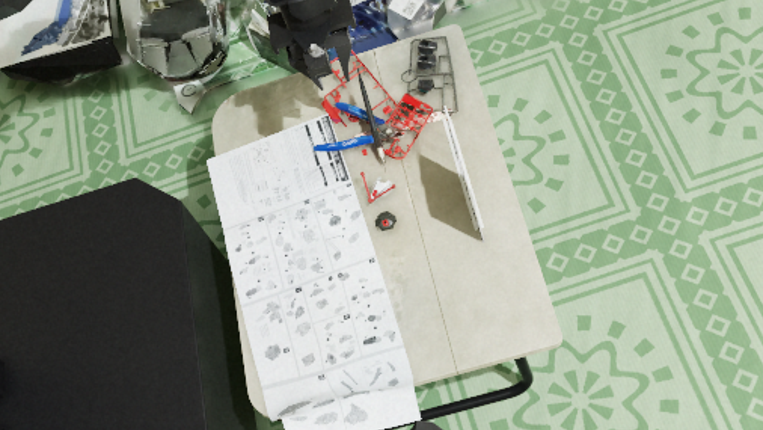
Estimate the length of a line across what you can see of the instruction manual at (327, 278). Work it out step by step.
Real size ~ 18.5 cm
Edges: (239, 301), (379, 265)
Size in the image = sqrt((379 - 239)**2 + (301 - 265)**2) = 145 px
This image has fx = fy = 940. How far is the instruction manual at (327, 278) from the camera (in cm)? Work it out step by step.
Distance = focal length * real size / size in the image = 940 * 18.5 / 145 = 119.9 cm
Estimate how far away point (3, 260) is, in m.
1.312
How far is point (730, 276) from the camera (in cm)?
131.1
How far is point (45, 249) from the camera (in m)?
1.303
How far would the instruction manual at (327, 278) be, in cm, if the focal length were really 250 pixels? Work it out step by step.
Distance = focal length * real size / size in the image = 250 * 18.5 / 145 = 31.9 cm
